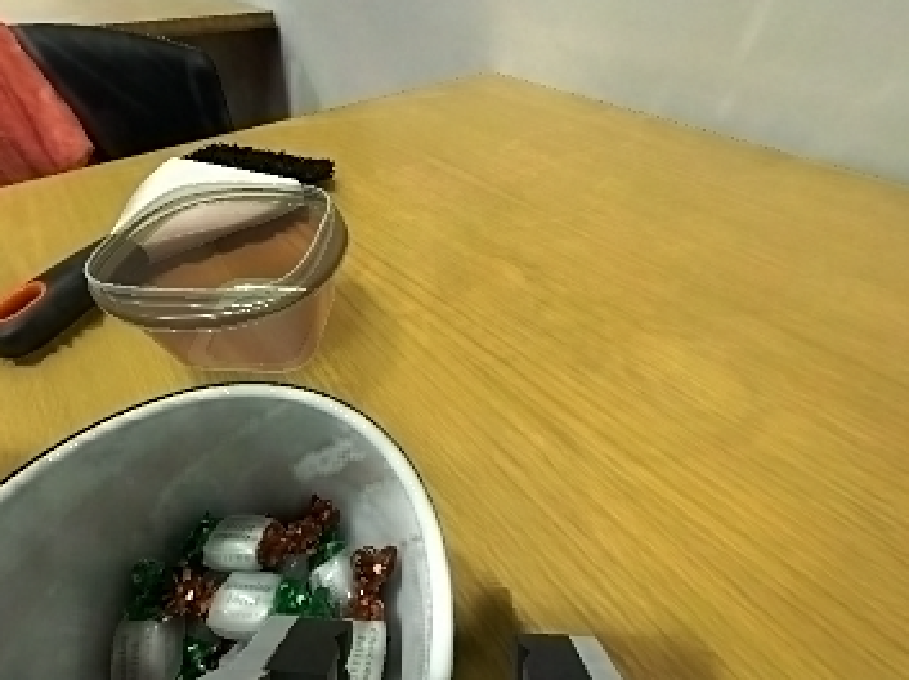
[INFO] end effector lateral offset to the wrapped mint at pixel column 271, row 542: Left 6.0cm.
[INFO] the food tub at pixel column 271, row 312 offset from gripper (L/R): Left 7.7cm.
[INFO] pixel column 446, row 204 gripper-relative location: Right 0.4cm / up 23.5cm / forward 27.7cm.
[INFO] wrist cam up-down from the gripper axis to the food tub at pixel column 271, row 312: Up 8.7cm.
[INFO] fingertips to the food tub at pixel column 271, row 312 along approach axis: 9.1cm.
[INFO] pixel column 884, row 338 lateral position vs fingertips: Right 30.3cm.
